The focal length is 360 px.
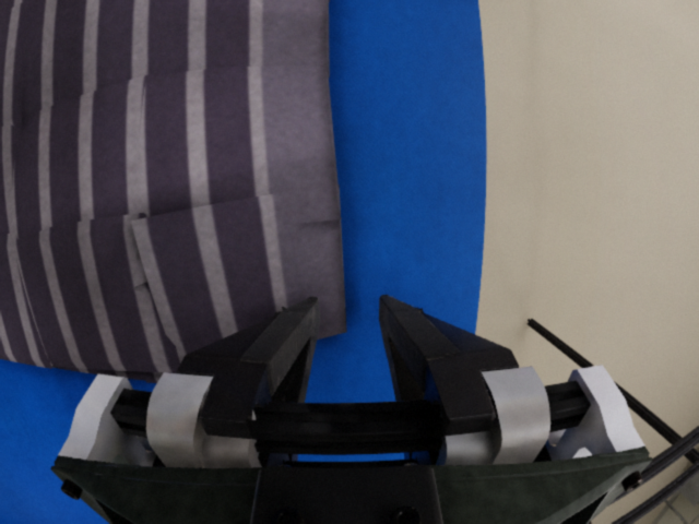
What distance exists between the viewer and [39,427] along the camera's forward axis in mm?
168

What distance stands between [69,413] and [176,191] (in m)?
0.173

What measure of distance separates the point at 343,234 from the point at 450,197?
0.054 meters

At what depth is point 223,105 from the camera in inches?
5.04

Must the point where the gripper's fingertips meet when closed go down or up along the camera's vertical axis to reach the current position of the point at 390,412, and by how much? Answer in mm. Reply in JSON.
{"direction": "down", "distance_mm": 18}

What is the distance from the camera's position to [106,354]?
0.141 m

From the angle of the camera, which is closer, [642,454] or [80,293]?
[642,454]

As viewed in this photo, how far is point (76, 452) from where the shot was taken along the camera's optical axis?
0.209 ft

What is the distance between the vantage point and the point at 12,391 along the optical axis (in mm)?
157

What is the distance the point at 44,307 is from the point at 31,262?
0.91 inches

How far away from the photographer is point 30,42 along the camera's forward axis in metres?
0.099

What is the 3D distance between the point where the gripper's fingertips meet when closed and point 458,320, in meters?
0.064

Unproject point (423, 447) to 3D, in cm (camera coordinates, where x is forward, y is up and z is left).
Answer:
(8.0, -4.6, -1.8)

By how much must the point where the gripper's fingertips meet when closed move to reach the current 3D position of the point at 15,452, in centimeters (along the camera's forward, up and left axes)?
(0.9, -13.6, 27.0)

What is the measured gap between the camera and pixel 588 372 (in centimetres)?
8.3

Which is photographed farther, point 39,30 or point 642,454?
point 39,30

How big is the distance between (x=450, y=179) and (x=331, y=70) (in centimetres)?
7.4

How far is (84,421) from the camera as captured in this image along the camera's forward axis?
71 millimetres

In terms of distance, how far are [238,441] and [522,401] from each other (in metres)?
0.064

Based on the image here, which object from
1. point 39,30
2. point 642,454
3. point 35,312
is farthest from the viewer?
point 35,312

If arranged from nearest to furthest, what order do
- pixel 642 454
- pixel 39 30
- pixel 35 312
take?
pixel 642 454, pixel 39 30, pixel 35 312

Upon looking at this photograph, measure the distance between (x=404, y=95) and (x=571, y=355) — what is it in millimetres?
1000

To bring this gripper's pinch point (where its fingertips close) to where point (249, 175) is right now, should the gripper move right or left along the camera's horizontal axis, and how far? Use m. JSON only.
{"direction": "left", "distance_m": 0.039}

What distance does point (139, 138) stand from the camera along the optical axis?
124 mm

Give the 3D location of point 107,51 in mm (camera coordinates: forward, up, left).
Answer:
(112, 91, 105)

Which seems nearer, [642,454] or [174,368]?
[642,454]

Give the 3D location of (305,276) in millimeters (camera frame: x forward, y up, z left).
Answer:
(153, -6, 19)
